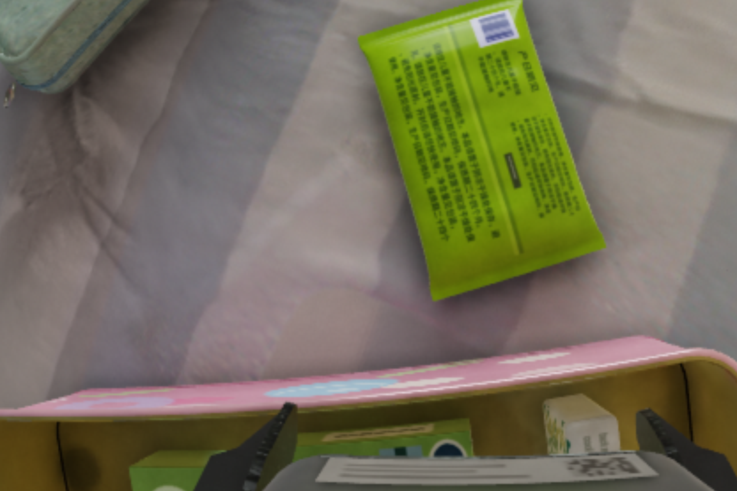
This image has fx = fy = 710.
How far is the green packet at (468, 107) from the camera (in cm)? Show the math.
Physical span: about 10.9 cm
Opposite edges: (439, 12), (519, 274)
Span in pixels = sqrt((519 - 439)^2 + (274 - 12)^2) = 274 px
Distance from the camera = focal length * physical span / span in pixels = 710 * 10.9 / 274 = 28.2 cm
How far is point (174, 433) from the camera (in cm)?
26.3
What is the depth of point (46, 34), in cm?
25.0
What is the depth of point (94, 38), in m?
0.27
